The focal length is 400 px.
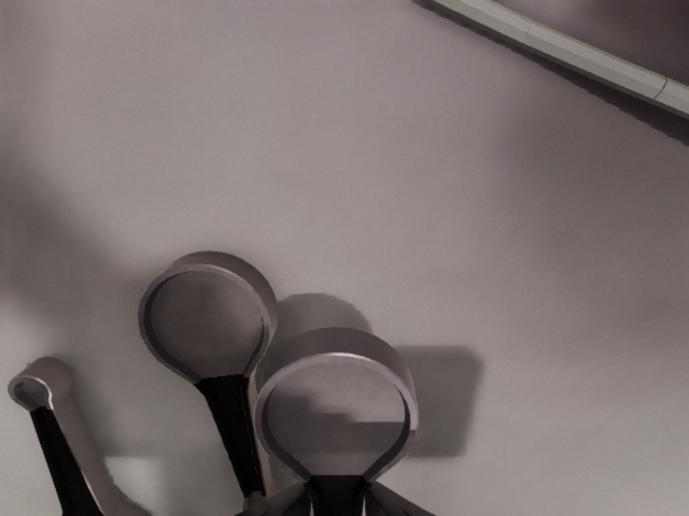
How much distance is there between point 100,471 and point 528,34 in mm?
271

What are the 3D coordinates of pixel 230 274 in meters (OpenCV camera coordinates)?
(-0.044, 0.007, 0.155)

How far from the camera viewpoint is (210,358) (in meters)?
0.17

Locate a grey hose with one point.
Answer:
[630,77]

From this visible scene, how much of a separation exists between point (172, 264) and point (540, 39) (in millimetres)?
158

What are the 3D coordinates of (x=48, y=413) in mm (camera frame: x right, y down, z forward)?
(-137, 72, 183)

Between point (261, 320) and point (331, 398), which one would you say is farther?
point (261, 320)

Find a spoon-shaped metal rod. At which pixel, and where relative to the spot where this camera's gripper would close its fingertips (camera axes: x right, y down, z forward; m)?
(359, 419), offset (0.006, -0.037, -0.023)

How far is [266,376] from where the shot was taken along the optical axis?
0.425ft

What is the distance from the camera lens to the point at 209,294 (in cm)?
16.1

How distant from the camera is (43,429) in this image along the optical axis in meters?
0.18

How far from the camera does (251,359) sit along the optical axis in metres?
0.17

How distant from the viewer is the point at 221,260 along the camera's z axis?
160 millimetres

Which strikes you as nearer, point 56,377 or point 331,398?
point 331,398

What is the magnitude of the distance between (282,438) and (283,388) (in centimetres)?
2.1

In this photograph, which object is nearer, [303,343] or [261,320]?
[303,343]

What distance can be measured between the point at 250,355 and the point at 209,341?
18 mm

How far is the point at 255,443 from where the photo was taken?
184 mm

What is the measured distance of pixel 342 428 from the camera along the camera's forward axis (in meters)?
0.14
